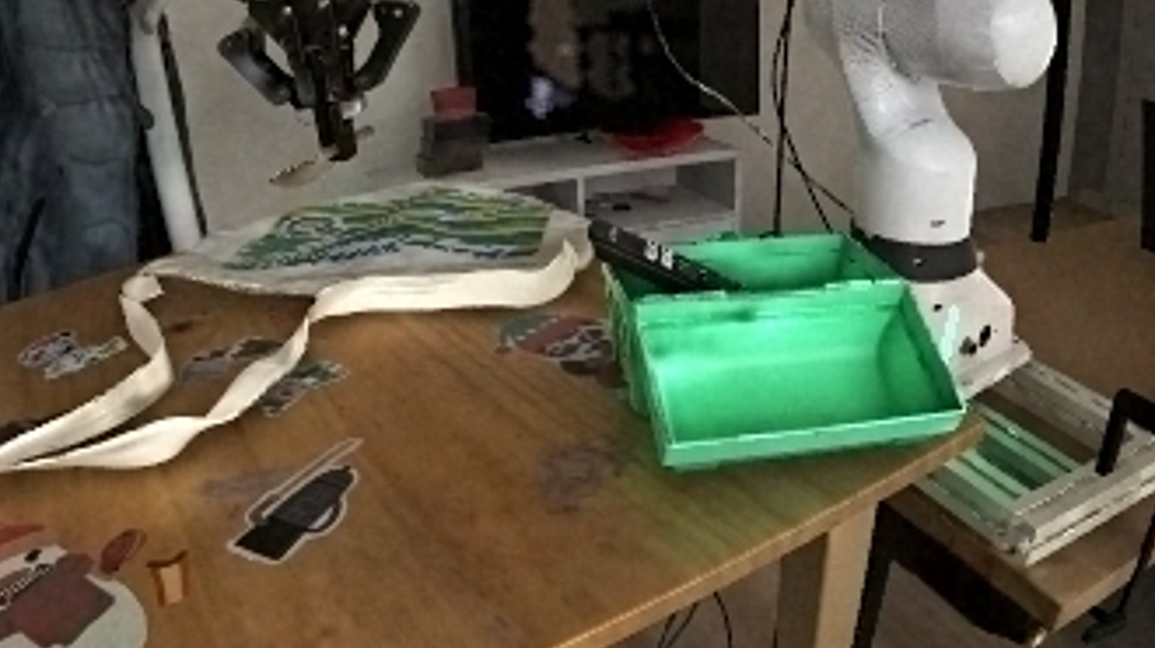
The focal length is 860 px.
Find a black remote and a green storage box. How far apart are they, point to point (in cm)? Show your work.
Black remote: pixel (635, 260), depth ≈ 40.9 cm
Green storage box: pixel (785, 338), depth ≈ 39.7 cm
Difference across the image ≈ 8.0 cm
Depth difference = 40.9 - 39.7 = 1.2 cm
Total distance = sqrt(difference across the image^2 + depth difference^2) = sqrt(8.0^2 + 1.2^2) = 8.1 cm
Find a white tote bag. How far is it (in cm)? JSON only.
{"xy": [407, 271], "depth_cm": 57.8}
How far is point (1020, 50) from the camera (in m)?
0.551
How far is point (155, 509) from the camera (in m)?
0.366
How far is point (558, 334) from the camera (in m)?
0.502
